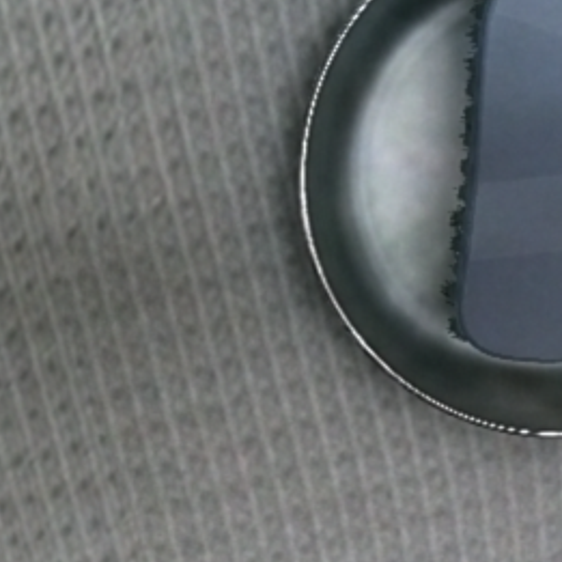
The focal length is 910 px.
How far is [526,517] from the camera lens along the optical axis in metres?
0.271

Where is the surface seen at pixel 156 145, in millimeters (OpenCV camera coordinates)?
(-35, -38, 249)

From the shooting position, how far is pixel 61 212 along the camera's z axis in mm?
251

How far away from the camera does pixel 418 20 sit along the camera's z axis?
24.4 cm

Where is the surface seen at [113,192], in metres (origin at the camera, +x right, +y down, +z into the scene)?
(-0.047, -0.025, 0.251)

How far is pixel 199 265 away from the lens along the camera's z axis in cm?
25.5

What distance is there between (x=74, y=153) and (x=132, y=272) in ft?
0.121

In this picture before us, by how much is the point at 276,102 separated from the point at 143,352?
3.13 inches

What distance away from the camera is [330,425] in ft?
0.866

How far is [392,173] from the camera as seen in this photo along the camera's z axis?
0.824 feet

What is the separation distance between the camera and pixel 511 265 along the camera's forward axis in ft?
0.739

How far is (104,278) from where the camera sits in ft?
0.835

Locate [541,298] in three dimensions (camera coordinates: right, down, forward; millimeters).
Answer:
(64, 4, 227)

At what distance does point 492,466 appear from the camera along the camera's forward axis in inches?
10.55
